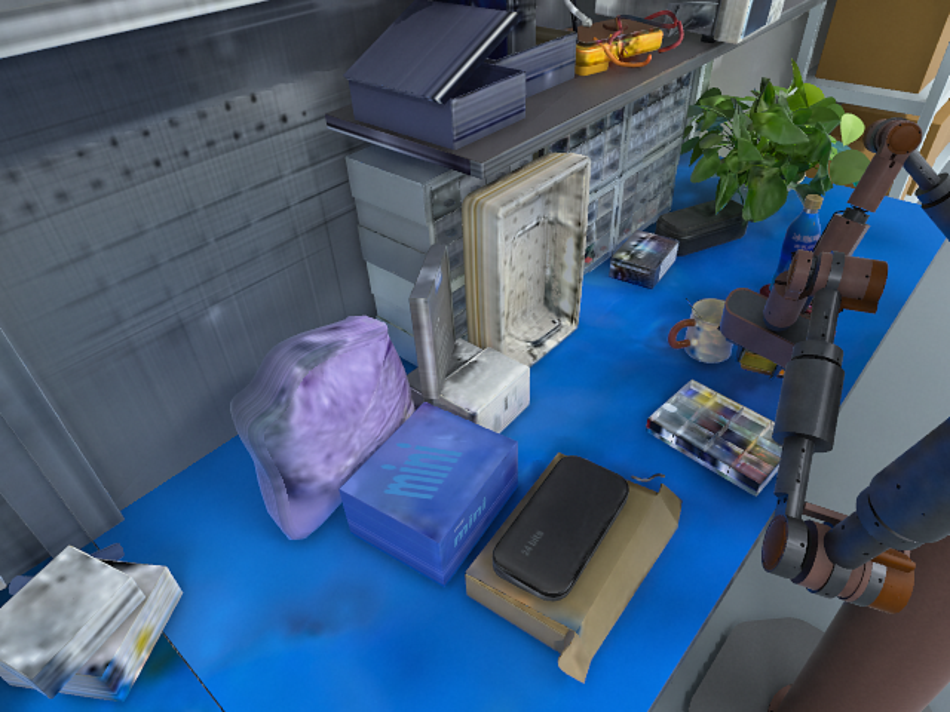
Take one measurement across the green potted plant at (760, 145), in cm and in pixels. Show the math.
Physical span ≈ 37.3 cm
Opposite edges: (693, 170), (846, 114)
Span in the image = √((846 - 693)² + (170 - 114)²) = 163 px
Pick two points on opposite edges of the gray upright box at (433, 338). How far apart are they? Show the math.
Physical span ≈ 21.9 cm
Opposite edges: (426, 255), (438, 398)
Span in the image = √((438 - 426)² + (398 - 255)²) = 144 px
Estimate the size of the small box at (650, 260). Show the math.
Physical span ≈ 12.6 cm
Opposite edges: (616, 250), (670, 266)
Span in the image = √((670 - 616)² + (266 - 250)²) = 56 px
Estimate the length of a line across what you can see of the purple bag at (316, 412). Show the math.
Physical span ≈ 28.0 cm
Opposite edges: (259, 484), (386, 324)
Span in the image = √((386 - 259)² + (484 - 324)²) = 204 px
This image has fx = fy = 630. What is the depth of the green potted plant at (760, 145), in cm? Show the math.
Distance = focal length × physical span / span in the image = 630 × 37.3 / 163 = 144.2 cm
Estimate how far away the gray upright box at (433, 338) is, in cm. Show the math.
Distance = focal length × physical span / span in the image = 630 × 21.9 / 144 = 95.8 cm
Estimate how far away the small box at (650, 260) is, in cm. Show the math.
Distance = focal length × physical span / span in the image = 630 × 12.6 / 56 = 141.8 cm
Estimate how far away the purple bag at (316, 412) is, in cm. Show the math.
Distance = focal length × physical span / span in the image = 630 × 28.0 / 204 = 86.5 cm
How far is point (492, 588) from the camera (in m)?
0.780
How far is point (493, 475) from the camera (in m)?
0.857
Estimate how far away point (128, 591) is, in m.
0.746
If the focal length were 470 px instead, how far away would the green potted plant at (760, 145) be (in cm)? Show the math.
Distance = focal length × physical span / span in the image = 470 × 37.3 / 163 = 107.6 cm
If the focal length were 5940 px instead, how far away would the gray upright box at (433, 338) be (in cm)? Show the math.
Distance = focal length × physical span / span in the image = 5940 × 21.9 / 144 = 903.4 cm
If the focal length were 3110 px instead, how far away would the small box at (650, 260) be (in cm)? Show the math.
Distance = focal length × physical span / span in the image = 3110 × 12.6 / 56 = 699.8 cm
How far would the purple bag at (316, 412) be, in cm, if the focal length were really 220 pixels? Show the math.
Distance = focal length × physical span / span in the image = 220 × 28.0 / 204 = 30.2 cm
